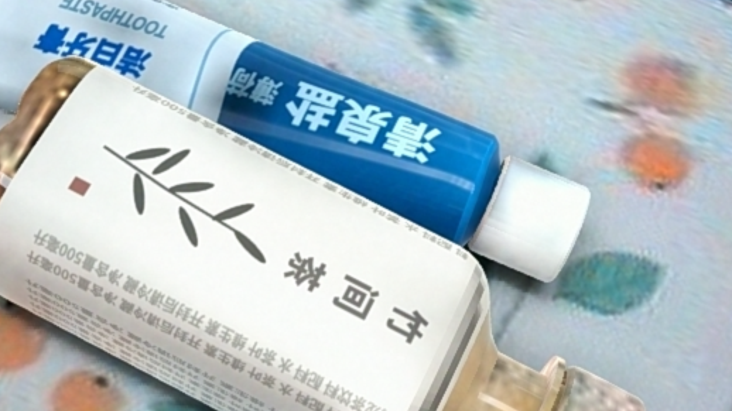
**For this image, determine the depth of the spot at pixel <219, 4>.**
About 414 millimeters.

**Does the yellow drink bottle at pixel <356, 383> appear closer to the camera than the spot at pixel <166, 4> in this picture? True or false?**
True.

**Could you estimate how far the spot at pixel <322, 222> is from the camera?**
About 322 millimeters.

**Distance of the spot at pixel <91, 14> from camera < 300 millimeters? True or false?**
False.

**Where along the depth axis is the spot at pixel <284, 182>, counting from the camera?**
About 326 millimeters.

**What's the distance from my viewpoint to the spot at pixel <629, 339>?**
About 387 millimeters.

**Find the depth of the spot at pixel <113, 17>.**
About 393 millimeters.

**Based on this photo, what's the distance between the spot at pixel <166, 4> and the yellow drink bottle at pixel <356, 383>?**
About 151 millimeters.

